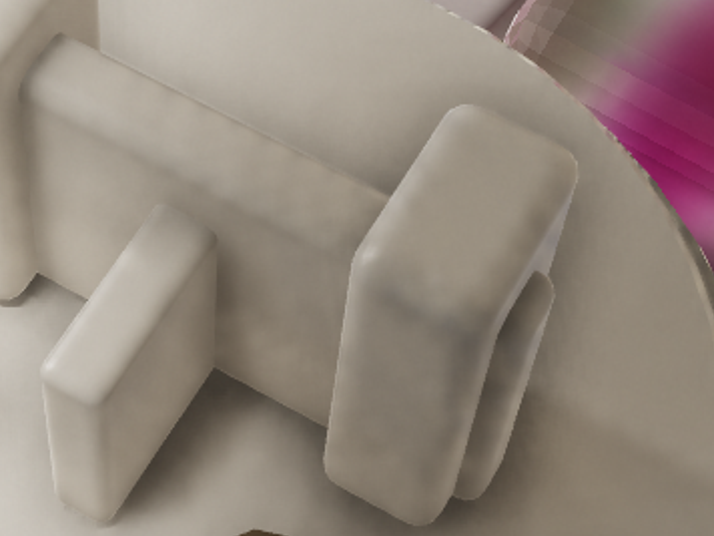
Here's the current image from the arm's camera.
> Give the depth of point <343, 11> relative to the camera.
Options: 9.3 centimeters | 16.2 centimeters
9.3 centimeters
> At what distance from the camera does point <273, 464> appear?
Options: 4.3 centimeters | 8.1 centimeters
8.1 centimeters
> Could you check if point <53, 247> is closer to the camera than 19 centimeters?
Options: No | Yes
Yes
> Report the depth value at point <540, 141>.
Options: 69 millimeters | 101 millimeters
69 millimeters
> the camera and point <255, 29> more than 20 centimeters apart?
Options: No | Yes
No
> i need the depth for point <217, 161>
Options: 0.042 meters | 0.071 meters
0.071 meters
